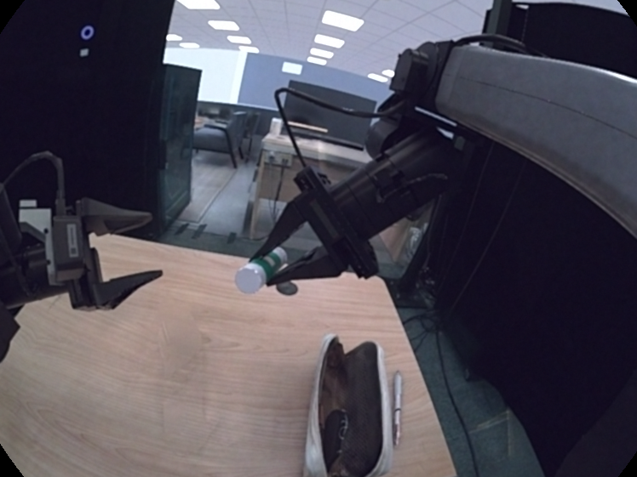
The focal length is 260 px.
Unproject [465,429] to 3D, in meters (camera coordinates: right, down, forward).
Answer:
(0.661, 0.867, 0.831)

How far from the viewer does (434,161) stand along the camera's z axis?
0.18 m

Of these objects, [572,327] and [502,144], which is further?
[502,144]

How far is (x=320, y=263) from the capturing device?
207 millimetres

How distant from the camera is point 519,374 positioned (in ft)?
3.10

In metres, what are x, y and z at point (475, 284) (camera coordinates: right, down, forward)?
(0.854, 0.250, 1.238)

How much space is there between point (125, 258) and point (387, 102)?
1.979 ft

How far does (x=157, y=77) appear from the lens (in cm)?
100.3

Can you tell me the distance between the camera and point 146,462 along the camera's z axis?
190 mm

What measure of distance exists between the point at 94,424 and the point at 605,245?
1.51 metres

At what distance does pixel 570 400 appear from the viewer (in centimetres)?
61.6

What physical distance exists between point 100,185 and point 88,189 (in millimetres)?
229

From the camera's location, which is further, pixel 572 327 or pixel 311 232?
pixel 311 232

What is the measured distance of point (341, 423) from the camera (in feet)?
0.88

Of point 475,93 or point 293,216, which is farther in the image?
point 293,216

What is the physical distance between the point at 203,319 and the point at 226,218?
1687mm

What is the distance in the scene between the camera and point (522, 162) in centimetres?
98.9
